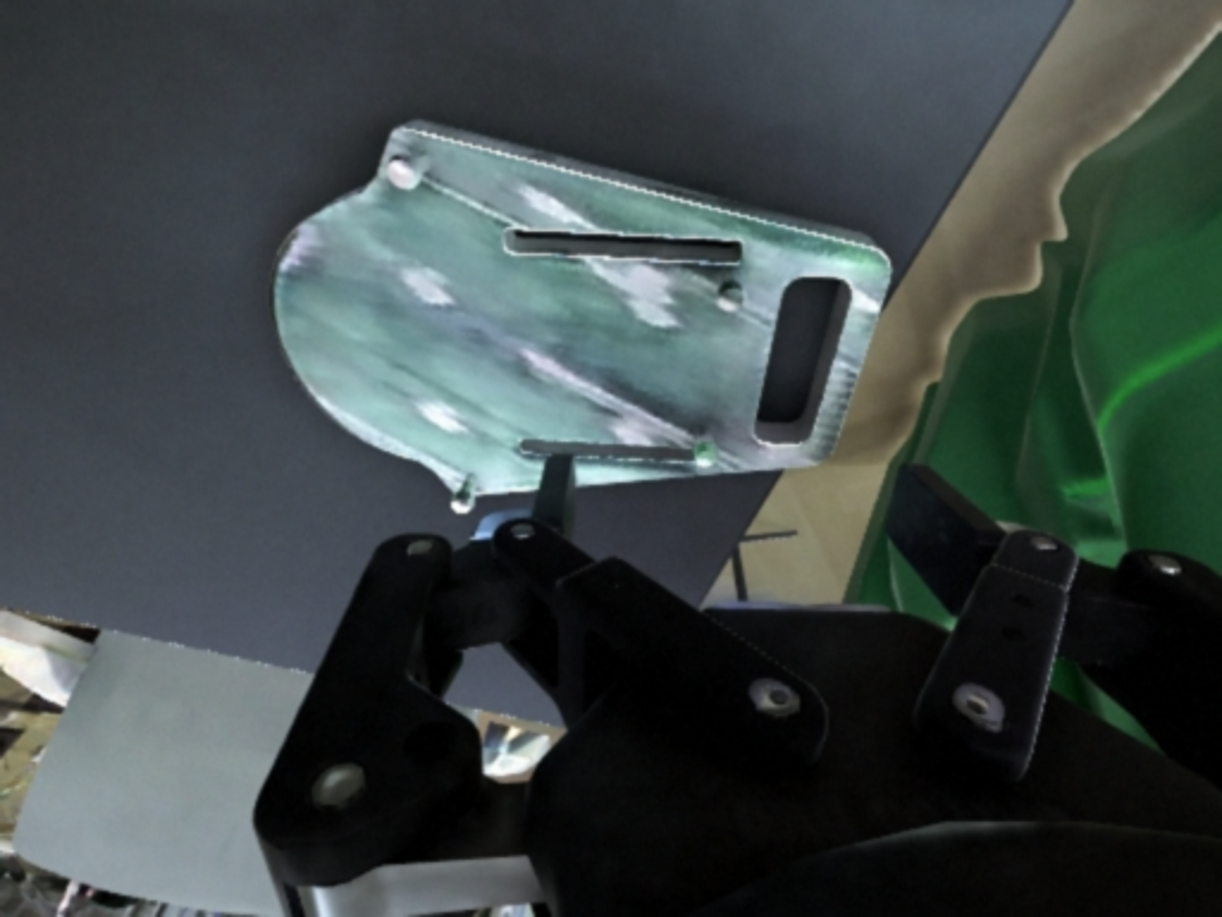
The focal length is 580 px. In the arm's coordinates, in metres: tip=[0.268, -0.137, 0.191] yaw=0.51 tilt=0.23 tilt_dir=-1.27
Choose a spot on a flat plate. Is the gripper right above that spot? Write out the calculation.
Flat plate: at (619, 361)
Going straight down, the gripper lands at: (699, 313)
Offset right in the picture ≈ -0.036 m
Offset up in the picture ≈ -0.026 m
Picture right, in the arm's axes = (cos(yaw), sin(yaw)) = (cos(0.51), sin(0.51)) = (0.873, 0.488)
Picture up, in the arm's axes = (-sin(yaw), cos(yaw)) = (-0.488, 0.873)
Move = offset right * picture right + offset up * picture up = -0.036 * (0.873, 0.488) + (-0.026) * (-0.488, 0.873) = (-0.019, -0.040) m
Target = tip + move = (0.268, -0.137) + (-0.019, -0.040) = (0.249, -0.177) m
Length of the move = sqrt((-0.019)^2 + (-0.040)^2) = 0.044 m
Lined up (within 0.02 m)? 0.044 >= 0.02, so no
